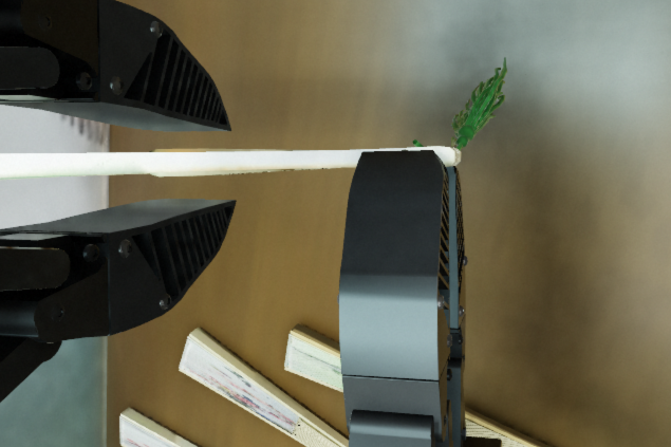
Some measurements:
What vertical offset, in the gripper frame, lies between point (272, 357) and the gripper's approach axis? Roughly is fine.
6 inches down
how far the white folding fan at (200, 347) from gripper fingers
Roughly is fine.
approx. 12 inches
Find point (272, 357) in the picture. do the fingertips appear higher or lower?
higher
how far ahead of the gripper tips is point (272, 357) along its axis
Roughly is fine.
approx. 9 inches
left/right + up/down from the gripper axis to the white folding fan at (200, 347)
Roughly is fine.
5 inches left, 5 inches down
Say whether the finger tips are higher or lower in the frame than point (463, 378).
higher
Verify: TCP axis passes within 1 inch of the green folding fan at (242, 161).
yes
